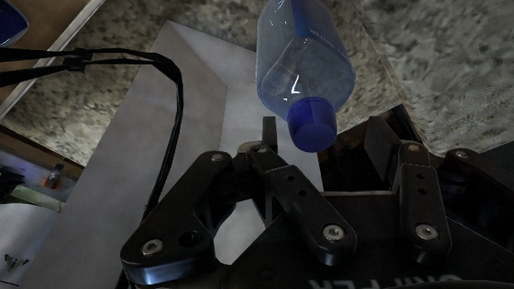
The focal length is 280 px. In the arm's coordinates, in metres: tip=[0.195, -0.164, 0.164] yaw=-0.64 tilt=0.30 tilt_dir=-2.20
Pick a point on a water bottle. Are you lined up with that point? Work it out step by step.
Water bottle: pixel (298, 50)
Where the gripper would land: (299, 16)
Gap right in the image ≈ -0.012 m
Gap up in the image ≈ 0.030 m (as if seen from straight overhead; perspective puts the point's pixel below the landing spot)
Image right, in the arm's axes = (cos(yaw), sin(yaw)) = (cos(-0.64), sin(-0.64)) = (0.802, -0.597)
Image up, in the arm's axes = (-sin(yaw), cos(yaw)) = (0.597, 0.802)
Move = gap right · image right + gap up · image up = -0.012 · (0.802, -0.597) + 0.030 · (0.597, 0.802) = (0.008, 0.031) m
Target = tip + move = (0.195, -0.164) + (0.008, 0.031) = (0.203, -0.133) m
Length of the move = √(0.008² + 0.031²) = 0.032 m
Lined up (within 0.02 m)? 0.032 ≥ 0.02, so no
